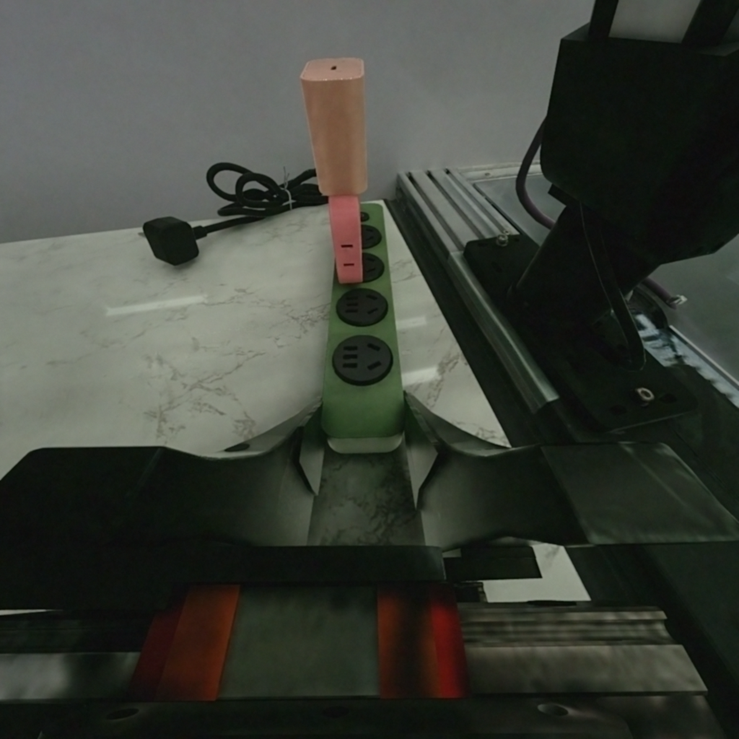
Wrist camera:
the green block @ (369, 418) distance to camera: 12.7 centimeters
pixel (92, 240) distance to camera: 27.8 centimeters
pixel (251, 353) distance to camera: 18.8 centimeters
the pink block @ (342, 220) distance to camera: 13.6 centimeters
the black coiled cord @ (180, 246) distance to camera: 23.0 centimeters
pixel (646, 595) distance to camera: 11.7 centimeters
